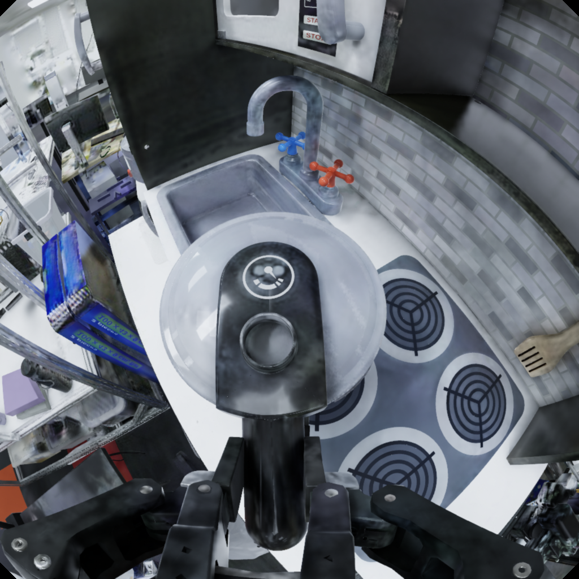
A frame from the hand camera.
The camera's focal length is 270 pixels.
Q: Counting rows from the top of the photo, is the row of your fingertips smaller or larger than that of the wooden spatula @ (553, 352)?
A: Larger
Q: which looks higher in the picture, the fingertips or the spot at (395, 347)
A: The spot at (395, 347)
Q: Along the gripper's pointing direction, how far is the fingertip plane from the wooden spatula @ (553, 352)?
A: About 6.7 cm
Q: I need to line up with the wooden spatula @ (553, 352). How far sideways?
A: Right 27.5 cm
